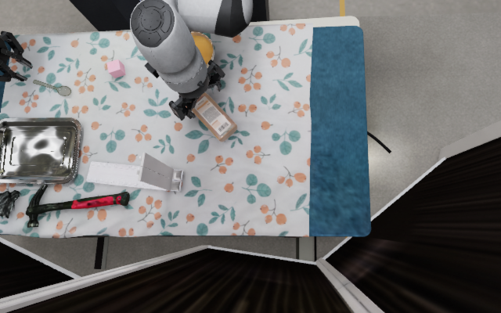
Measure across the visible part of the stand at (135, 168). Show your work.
Physical size ≈ 26.8 cm
Edge pixels: (90, 164), (183, 174)
Apparent size = √((183 - 90)² + (174 - 164)²) = 94 px
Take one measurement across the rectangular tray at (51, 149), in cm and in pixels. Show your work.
Physical size ≈ 19.2 cm
Edge pixels: (40, 117), (40, 183)
Apparent size = 183 - 117 = 66 px
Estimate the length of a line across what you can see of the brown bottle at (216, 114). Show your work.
Physical size ≈ 6.2 cm
Edge pixels: (205, 125), (222, 109)
Apparent size = √((222 - 205)² + (125 - 109)²) = 23 px
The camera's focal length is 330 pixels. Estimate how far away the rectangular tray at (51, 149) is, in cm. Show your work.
Distance from the camera = focal length × physical size / apparent size = 330 × 19.2 / 66 = 96.0 cm
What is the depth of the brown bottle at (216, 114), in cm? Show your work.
Distance from the camera = focal length × physical size / apparent size = 330 × 6.2 / 23 = 89.0 cm
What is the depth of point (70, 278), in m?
1.518
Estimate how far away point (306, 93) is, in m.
0.912
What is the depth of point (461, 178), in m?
1.007
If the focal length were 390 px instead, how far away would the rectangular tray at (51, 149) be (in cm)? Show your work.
Distance from the camera = focal length × physical size / apparent size = 390 × 19.2 / 66 = 113.5 cm
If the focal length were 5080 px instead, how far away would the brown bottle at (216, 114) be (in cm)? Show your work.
Distance from the camera = focal length × physical size / apparent size = 5080 × 6.2 / 23 = 1369.4 cm
